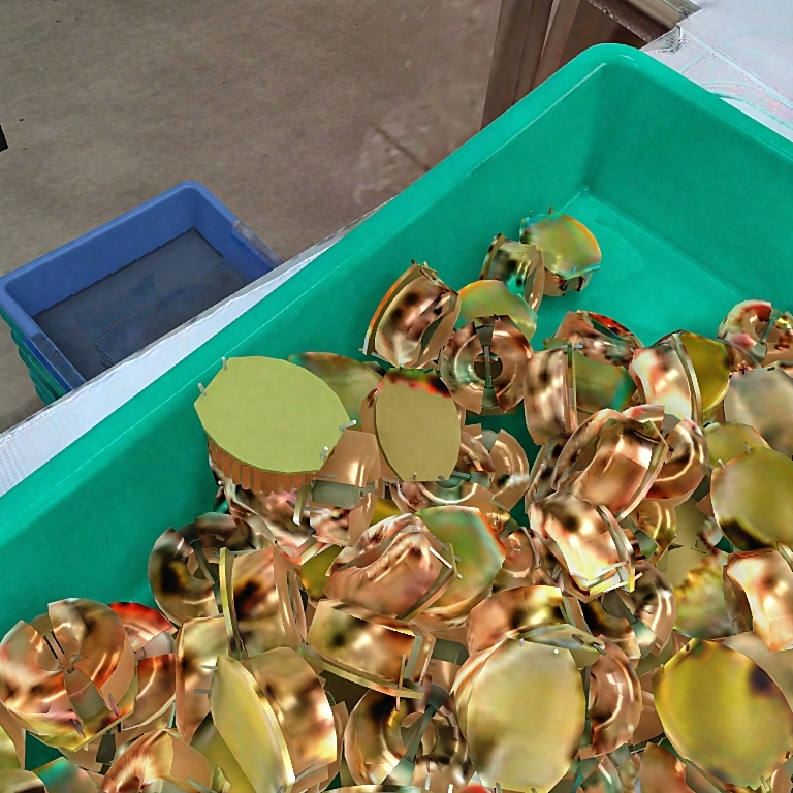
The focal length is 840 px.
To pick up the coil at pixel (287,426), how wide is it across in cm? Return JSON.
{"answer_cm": 3.3}
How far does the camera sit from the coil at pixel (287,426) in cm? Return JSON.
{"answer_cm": 19.1}
